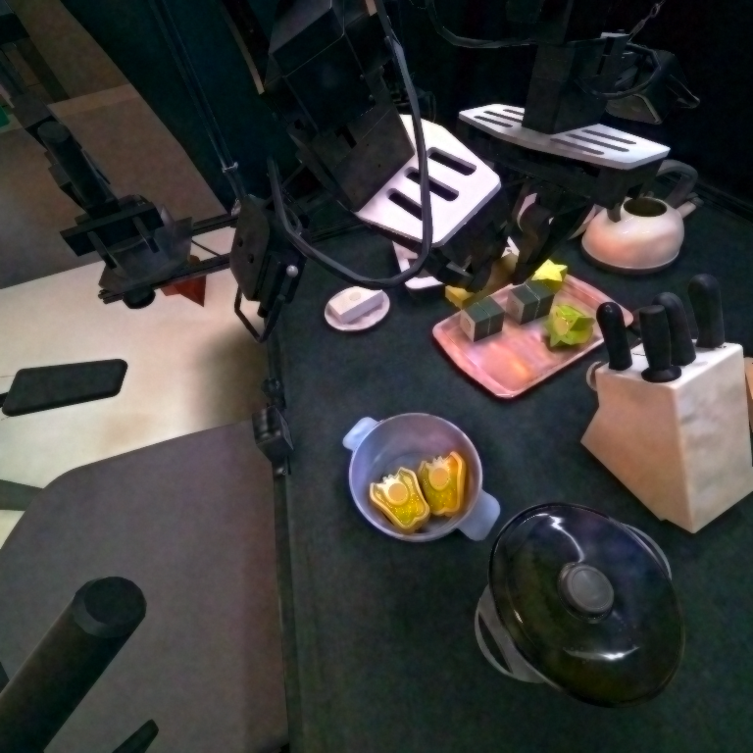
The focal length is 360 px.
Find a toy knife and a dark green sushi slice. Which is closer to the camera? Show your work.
Toy knife: at (705, 300), depth ≈ 25.9 cm
Dark green sushi slice: at (523, 300), depth ≈ 46.1 cm
Depths: 25.9 < 46.1
Closer: toy knife
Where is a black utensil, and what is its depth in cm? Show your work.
Location: (661, 358)
Endpoints: (658, 304), (661, 383)
Apparent size = √((661 − 658)² + (383 − 304)²) = 79 px
Actual size ≈ 5.6 cm
Depth = focal length × actual size / apparent size = 360 × 5.6 / 79 = 25.5 cm
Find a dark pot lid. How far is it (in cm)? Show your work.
Location: (577, 626)
Endpoints: (526, 665), (646, 545)
Apparent size = √((646 − 526)² + (665 − 545)²) = 170 px
Actual size ≈ 11.6 cm
Depth = focal length × actual size / apparent size = 360 × 11.6 / 170 = 24.6 cm
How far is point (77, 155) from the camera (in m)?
0.342
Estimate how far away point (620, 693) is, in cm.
21.0
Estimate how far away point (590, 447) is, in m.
0.358
